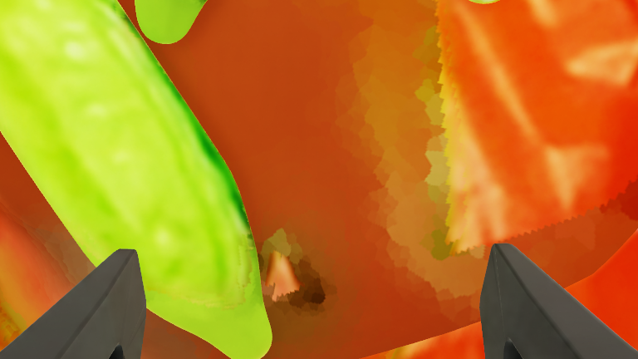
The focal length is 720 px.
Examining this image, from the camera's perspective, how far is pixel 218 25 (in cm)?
20.6

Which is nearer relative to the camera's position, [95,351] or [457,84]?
[95,351]

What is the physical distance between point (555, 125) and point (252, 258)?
86mm

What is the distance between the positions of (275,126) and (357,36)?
35 mm

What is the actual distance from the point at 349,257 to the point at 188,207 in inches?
2.08

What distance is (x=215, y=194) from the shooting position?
0.183 metres

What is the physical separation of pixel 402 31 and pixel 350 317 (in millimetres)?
82

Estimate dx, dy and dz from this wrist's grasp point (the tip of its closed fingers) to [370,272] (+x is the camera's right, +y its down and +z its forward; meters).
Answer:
(0.016, 0.011, 0.090)

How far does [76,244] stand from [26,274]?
3.8 cm

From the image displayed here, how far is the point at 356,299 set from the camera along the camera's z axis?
208mm

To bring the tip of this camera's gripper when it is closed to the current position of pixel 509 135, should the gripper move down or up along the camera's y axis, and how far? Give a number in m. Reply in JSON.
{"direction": "up", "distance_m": 0.027}

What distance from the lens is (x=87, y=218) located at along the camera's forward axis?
0.581 feet

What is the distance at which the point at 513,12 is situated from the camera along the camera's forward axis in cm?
18.5

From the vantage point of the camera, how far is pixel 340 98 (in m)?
0.200

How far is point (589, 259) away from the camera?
185mm

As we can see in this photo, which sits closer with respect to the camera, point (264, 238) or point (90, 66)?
point (90, 66)

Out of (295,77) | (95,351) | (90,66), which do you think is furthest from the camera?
(295,77)

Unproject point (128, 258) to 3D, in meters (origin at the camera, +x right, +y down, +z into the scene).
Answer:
(-0.029, 0.012, 0.108)

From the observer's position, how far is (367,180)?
0.663ft

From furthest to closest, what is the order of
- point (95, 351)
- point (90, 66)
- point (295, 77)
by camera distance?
point (295, 77) → point (90, 66) → point (95, 351)

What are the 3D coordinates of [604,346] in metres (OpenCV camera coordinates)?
(0.032, 0.019, 0.080)

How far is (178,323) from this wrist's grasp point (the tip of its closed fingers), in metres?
0.081

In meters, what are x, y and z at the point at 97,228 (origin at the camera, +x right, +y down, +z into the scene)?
(-0.054, 0.012, 0.177)

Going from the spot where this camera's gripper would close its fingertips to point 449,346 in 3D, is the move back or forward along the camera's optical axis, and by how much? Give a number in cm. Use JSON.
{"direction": "forward", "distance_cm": 3.2}

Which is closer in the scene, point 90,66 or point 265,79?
point 90,66

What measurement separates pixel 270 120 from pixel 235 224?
0.118 ft

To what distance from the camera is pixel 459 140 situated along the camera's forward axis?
19.4cm
